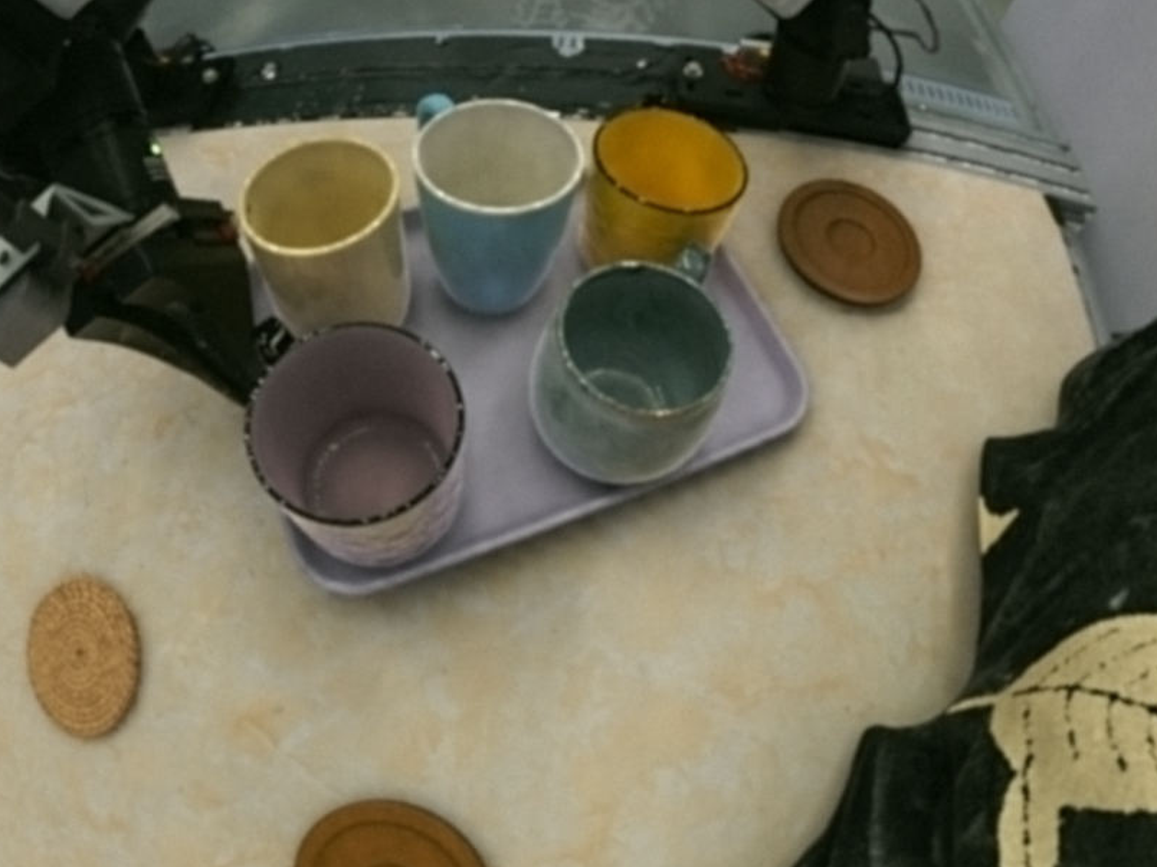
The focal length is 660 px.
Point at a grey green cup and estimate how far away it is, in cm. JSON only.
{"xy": [622, 375], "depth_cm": 37.2}
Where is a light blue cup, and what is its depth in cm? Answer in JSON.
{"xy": [515, 179], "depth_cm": 36.4}
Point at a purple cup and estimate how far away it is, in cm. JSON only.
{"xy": [396, 429], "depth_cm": 33.6}
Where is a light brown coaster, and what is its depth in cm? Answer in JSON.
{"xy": [76, 660], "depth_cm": 31.8}
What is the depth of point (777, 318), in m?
0.413
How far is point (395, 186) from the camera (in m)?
0.292
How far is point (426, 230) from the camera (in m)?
0.326
